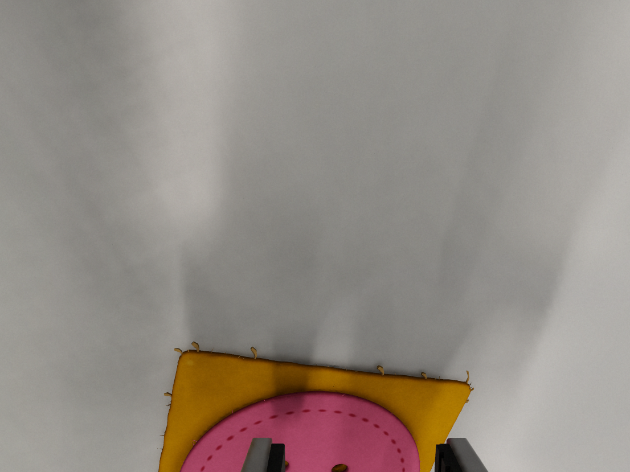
What distance is point (515, 123) from the camera at?
A. 5 cm B. 10 cm C. 14 cm D. 7 cm
B. 10 cm
What's the z-distance of point (54, 303) from the camera?
A. 5 cm B. 10 cm C. 14 cm D. 7 cm
B. 10 cm
What is the depth value of point (123, 89)?
A. 8 cm B. 15 cm
A. 8 cm
What's the z-distance of point (500, 269) from the camera?
A. 6 cm B. 11 cm
B. 11 cm
I want to know how far point (166, 197) is from the camera.
A. 20 cm B. 44 cm C. 97 cm D. 9 cm
D. 9 cm
